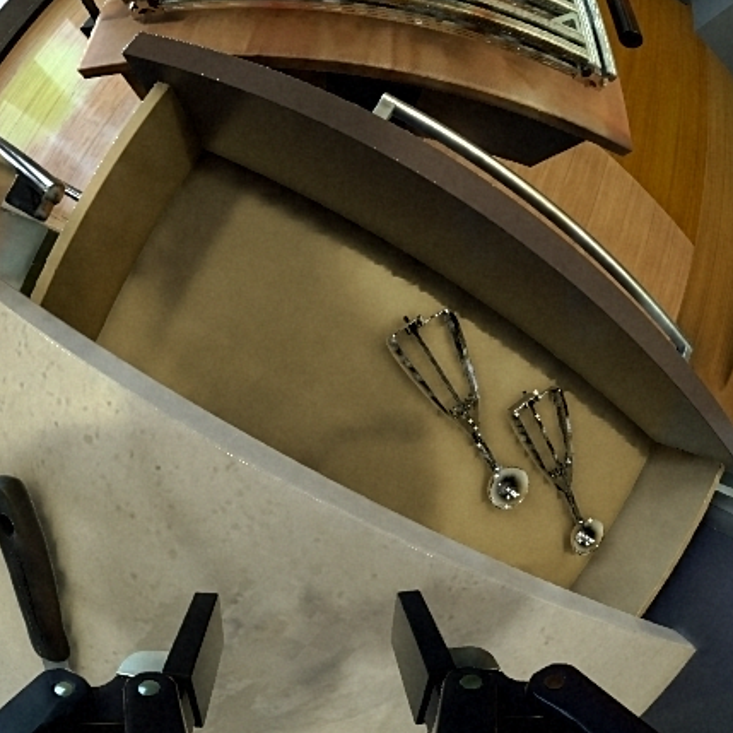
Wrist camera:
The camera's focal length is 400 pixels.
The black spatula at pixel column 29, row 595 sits 12.9 centimetres from the camera.
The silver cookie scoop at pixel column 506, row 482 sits 37.7 centimetres from the camera.
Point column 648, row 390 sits 29.9 centimetres from the camera.
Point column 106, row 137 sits 91.4 centimetres from the camera.
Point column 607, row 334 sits 26.1 centimetres from the camera.
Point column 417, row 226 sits 28.4 centimetres from the camera.
